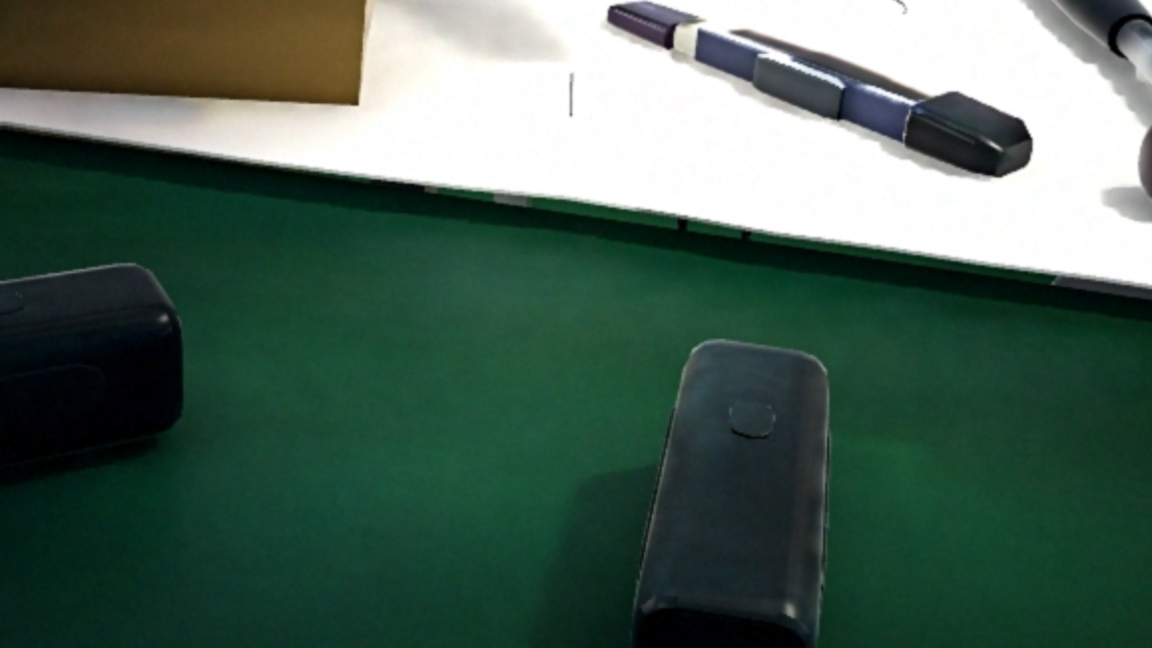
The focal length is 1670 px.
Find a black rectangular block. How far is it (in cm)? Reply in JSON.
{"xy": [752, 581], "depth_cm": 28.2}
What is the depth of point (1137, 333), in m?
0.456
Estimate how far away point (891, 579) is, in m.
0.342
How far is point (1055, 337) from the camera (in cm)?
44.9
